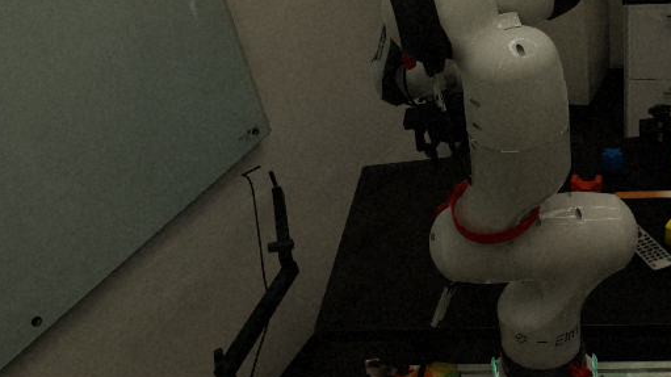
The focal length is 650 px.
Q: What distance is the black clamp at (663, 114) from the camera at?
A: 1.47 meters.
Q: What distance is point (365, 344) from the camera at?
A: 2.37 meters.
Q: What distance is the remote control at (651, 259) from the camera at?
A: 1.21 meters.
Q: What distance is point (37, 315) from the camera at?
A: 1.39 meters.
